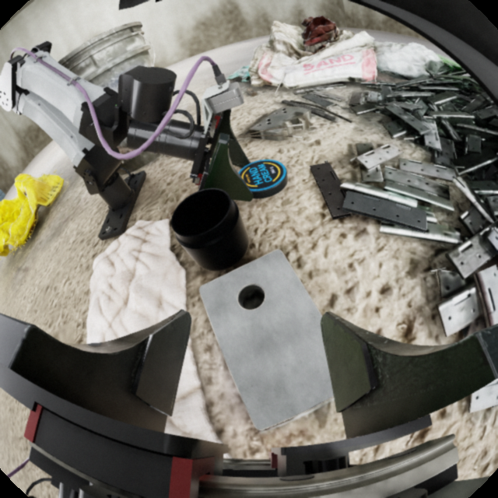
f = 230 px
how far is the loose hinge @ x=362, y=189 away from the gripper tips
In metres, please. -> 0.264 metres
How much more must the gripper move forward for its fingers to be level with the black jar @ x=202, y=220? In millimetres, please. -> 188 millimetres
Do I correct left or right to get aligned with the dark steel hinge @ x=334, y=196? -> Right
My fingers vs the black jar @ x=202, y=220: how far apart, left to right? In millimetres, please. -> 74 millimetres to the left
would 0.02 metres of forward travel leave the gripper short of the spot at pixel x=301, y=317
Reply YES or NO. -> YES
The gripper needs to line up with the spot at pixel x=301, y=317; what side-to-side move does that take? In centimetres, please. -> 4.8 centimetres to the right
